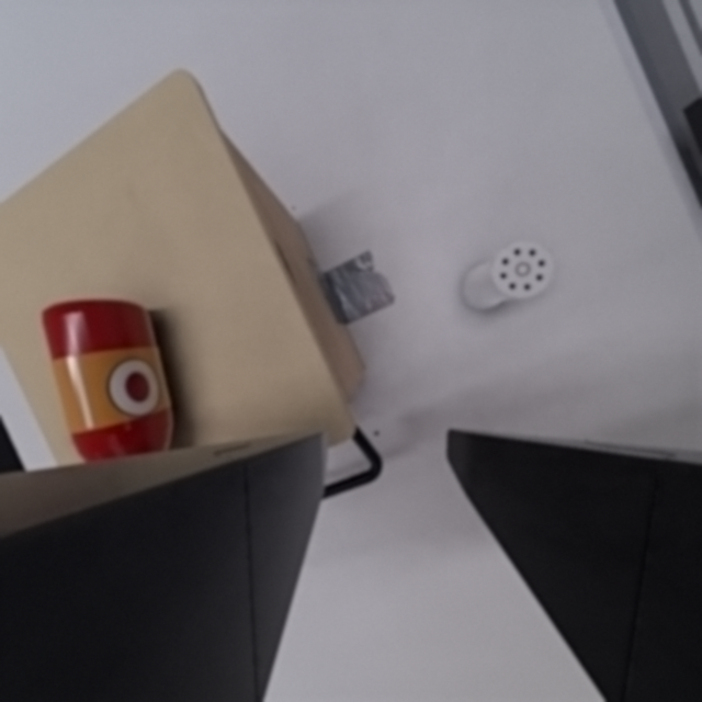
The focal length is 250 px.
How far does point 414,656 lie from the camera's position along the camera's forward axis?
0.212 m

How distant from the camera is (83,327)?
80 mm

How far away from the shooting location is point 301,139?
0.192 meters

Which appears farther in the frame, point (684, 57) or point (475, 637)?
point (475, 637)

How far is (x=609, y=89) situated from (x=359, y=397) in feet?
0.876

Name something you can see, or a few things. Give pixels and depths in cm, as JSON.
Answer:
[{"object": "white shaker", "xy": [488, 281], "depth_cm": 13.6}, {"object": "drawer", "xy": [344, 486], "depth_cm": 15.6}]

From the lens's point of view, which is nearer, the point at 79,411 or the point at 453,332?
the point at 79,411

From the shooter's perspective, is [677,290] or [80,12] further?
[80,12]

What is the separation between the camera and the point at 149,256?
4.13 inches

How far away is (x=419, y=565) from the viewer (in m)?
0.205

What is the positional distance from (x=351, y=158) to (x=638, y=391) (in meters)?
0.266

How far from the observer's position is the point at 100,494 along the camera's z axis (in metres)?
0.016

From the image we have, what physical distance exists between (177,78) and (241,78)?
0.147 m

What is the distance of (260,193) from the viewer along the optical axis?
122 millimetres

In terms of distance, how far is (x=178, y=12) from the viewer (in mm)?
199

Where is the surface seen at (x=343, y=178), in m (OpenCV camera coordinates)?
(-0.005, -0.133, 0.190)

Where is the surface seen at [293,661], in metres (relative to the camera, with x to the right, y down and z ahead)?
(-0.053, 0.289, 0.230)

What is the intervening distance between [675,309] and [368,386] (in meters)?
0.214
